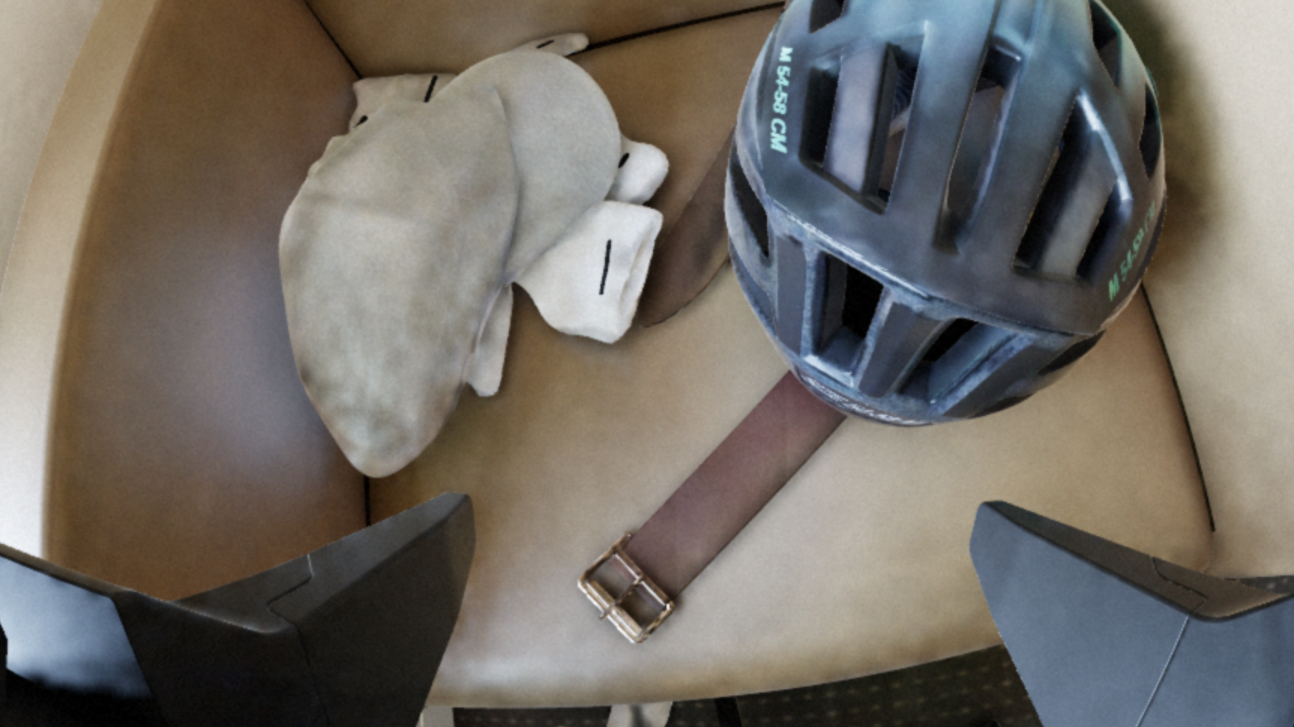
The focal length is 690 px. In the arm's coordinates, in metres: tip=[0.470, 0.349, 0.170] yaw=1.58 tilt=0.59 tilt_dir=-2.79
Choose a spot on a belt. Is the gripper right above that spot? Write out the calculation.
Belt: at (658, 550)
Going straight down, the gripper lands at: (786, 542)
Gap right in the image ≈ -0.069 m
Gap up in the image ≈ -0.004 m
Image right, in the arm's axes = (cos(yaw), sin(yaw)) = (cos(1.58), sin(1.58)) = (-0.009, 1.000)
Image up, in the arm's axes = (-sin(yaw), cos(yaw)) = (-1.000, -0.009)
Move = gap right × image right + gap up × image up = -0.069 × (-0.009, 1.000) + (-0.004) × (-1.000, -0.009) = (0.005, -0.069) m
Goal = tip + move = (0.470, 0.349) + (0.005, -0.069) = (0.475, 0.280) m
Distance to move = √(0.005² + (-0.069)²) = 0.069 m
Lined up (within 0.02 m)? 0.069 ≥ 0.02, so no
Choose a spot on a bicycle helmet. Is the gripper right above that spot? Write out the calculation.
Bicycle helmet: at (1063, 268)
Going straight down, the gripper lands at: (786, 542)
Gap right in the image ≈ 0.114 m
Gap up in the image ≈ 0.095 m
Image right, in the arm's axes = (cos(yaw), sin(yaw)) = (cos(1.58), sin(1.58)) = (-0.009, 1.000)
Image up, in the arm's axes = (-sin(yaw), cos(yaw)) = (-1.000, -0.009)
Move = gap right × image right + gap up × image up = 0.114 × (-0.009, 1.000) + 0.095 × (-1.000, -0.009) = (-0.096, 0.113) m
Goal = tip + move = (0.470, 0.349) + (-0.096, 0.113) = (0.374, 0.462) m
Distance to move = √((-0.096)² + 0.113²) = 0.148 m
Lined up (within 0.02 m)? 0.148 ≥ 0.02, so no
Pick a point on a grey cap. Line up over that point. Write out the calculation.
Grey cap: at (472, 171)
Going straight down, the gripper lands at: (786, 542)
Gap right in the image ≈ -0.173 m
Gap up in the image ≈ 0.201 m
Image right, in the arm's axes = (cos(yaw), sin(yaw)) = (cos(1.58), sin(1.58)) = (-0.009, 1.000)
Image up, in the arm's axes = (-sin(yaw), cos(yaw)) = (-1.000, -0.009)
Move = gap right × image right + gap up × image up = -0.173 × (-0.009, 1.000) + 0.201 × (-1.000, -0.009) = (-0.199, -0.175) m
Goal = tip + move = (0.470, 0.349) + (-0.199, -0.175) = (0.271, 0.174) m
Distance to move = √((-0.199)² + (-0.175)²) = 0.265 m
Lined up before the move (within 0.02 m)? 0.265 ≥ 0.02, so no
